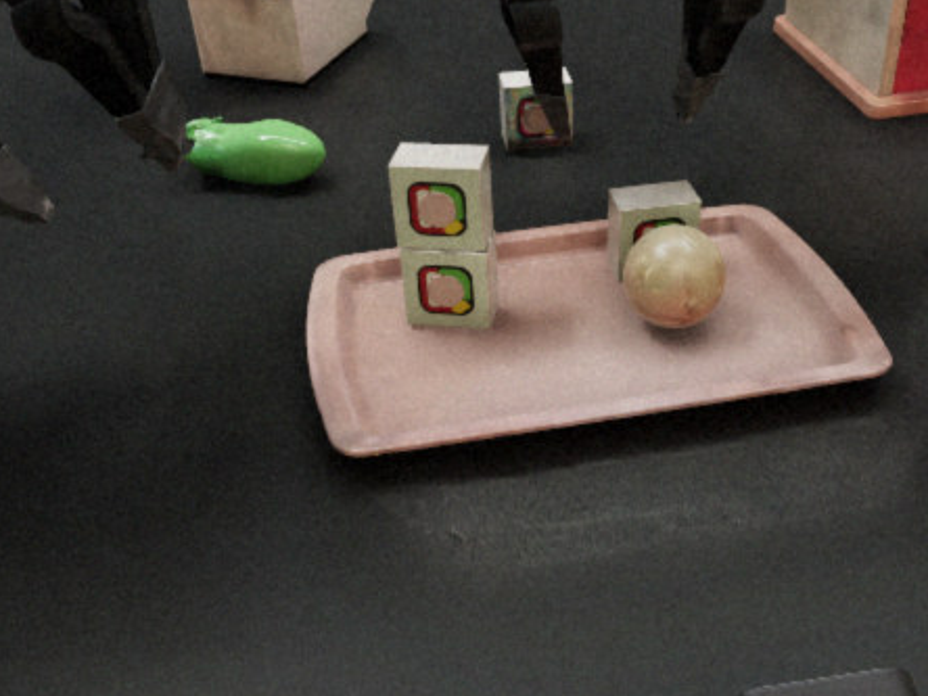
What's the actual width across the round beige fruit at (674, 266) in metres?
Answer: 0.041
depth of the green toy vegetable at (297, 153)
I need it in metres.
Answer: 0.561
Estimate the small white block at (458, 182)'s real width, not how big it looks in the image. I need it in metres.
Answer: 0.039
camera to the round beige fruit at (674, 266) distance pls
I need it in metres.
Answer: 0.432
